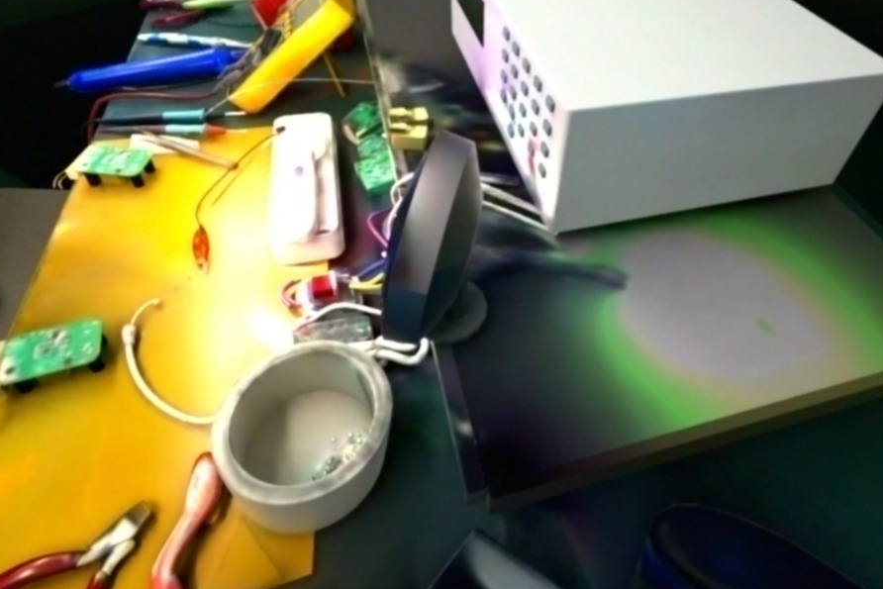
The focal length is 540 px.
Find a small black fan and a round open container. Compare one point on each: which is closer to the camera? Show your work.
Small black fan: at (431, 230), depth: about 24.7 cm
Round open container: at (273, 463), depth: about 35.0 cm
Compare the depths: 24.7 < 35.0
Answer: small black fan
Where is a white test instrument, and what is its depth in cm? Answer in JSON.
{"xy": [750, 103], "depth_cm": 35.3}
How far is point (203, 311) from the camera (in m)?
0.445
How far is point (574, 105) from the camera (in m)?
0.316
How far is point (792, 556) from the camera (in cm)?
24.4
